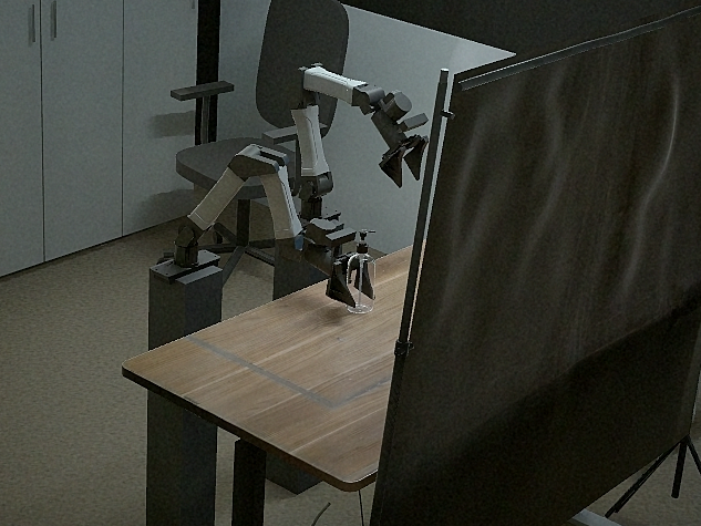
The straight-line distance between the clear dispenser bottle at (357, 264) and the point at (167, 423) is 2.6 ft.
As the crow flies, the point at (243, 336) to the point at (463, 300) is 2.6 ft.
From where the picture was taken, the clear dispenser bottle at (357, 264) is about 13.3 ft away.
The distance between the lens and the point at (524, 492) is 13.0 ft.
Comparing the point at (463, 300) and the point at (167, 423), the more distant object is the point at (167, 423).
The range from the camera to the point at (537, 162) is 11.3 ft.
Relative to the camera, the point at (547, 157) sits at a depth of 11.4 ft.
